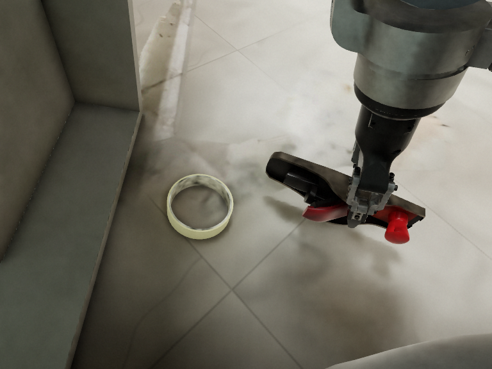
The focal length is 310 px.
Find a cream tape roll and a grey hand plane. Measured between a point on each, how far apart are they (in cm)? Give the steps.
Cream tape roll: pixel (185, 230), depth ≈ 37.1 cm
Grey hand plane: pixel (316, 178), depth ≈ 38.0 cm
Gap in the image plane ≈ 17.1 cm
Depth gap = 38.0 − 37.1 = 0.9 cm
Total distance = √(gap in the image plane² + depth gap²) = √(17.1² + 0.9²) = 17.1 cm
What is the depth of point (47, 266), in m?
0.319
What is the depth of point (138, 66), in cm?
40.5
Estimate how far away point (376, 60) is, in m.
0.204
